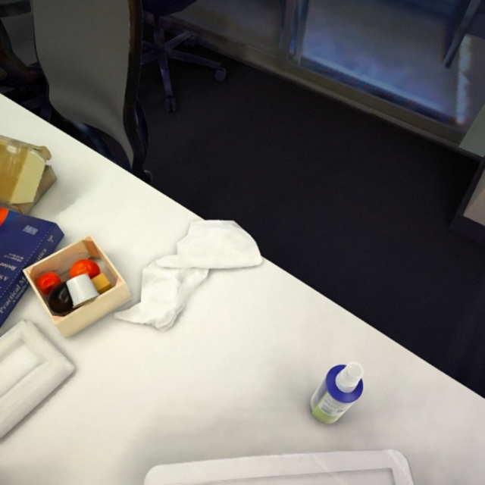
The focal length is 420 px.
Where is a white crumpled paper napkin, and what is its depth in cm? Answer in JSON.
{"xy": [160, 296], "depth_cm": 75.4}
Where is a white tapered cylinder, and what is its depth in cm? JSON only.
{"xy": [84, 289], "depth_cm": 70.4}
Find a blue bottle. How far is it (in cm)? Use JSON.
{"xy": [337, 401], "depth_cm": 55.6}
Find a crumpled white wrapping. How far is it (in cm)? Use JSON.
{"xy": [225, 239], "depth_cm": 83.6}
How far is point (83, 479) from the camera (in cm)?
60.9
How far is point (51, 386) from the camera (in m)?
0.67
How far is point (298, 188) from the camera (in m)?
1.96
